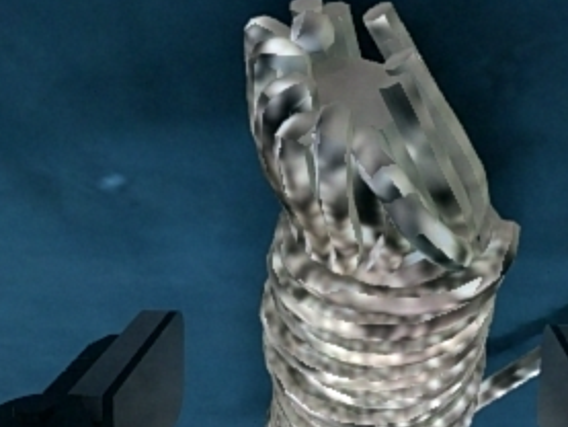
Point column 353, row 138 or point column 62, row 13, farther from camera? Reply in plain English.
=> I'd go with point column 62, row 13.
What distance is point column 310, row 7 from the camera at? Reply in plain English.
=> I'd say 4.7 inches.
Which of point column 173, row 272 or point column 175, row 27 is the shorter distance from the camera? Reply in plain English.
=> Should be point column 175, row 27.
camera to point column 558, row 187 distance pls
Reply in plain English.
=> Somewhere near 5.9 inches.
